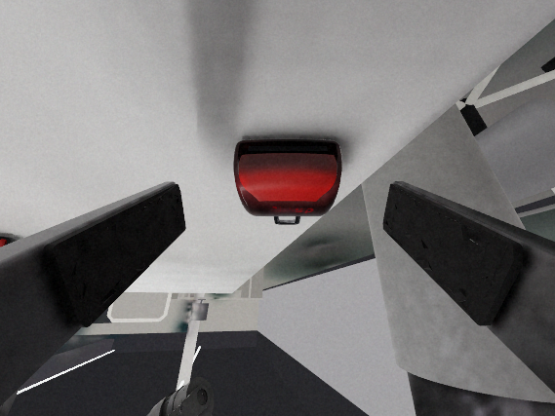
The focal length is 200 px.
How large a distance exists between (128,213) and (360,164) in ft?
0.362

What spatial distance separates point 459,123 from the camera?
0.249 meters

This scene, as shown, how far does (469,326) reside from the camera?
0.170 metres

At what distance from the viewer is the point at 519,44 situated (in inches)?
2.29

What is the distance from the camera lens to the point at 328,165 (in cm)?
8.8

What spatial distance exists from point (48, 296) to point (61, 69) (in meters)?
0.078

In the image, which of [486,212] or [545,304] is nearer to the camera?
[545,304]

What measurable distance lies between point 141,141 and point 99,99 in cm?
2.4

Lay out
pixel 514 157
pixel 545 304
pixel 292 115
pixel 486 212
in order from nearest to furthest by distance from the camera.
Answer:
pixel 545 304, pixel 292 115, pixel 486 212, pixel 514 157

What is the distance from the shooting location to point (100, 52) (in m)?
0.067

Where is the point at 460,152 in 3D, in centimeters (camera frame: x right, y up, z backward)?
(21.4, 6.6, -22.6)

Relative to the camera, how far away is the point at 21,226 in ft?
0.769

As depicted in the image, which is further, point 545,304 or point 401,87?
point 401,87

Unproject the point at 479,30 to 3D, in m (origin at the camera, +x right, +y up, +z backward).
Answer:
(0.060, 0.053, -0.056)

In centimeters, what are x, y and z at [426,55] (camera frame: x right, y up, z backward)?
(4.9, 5.0, -6.2)

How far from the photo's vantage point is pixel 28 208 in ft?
0.613

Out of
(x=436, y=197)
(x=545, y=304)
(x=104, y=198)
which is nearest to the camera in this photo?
(x=545, y=304)

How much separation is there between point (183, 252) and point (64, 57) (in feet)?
1.019

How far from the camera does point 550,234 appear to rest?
2.220 ft

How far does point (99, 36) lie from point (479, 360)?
0.961 ft

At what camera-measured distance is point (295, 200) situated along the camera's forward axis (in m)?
0.094

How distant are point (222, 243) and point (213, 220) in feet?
0.281

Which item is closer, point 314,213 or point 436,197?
point 436,197
